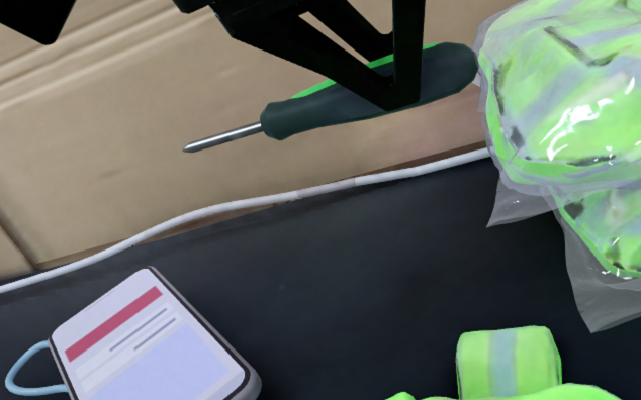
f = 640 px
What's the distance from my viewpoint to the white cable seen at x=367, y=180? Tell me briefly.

Approximately 43.4 cm.

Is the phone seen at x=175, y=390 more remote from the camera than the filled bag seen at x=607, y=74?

Yes

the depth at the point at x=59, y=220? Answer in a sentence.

I'd say 55.2 cm.

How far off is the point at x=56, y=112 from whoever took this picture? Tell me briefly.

Depth: 49.9 cm.

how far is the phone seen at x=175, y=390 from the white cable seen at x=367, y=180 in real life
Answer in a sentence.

They're about 20.2 cm apart.

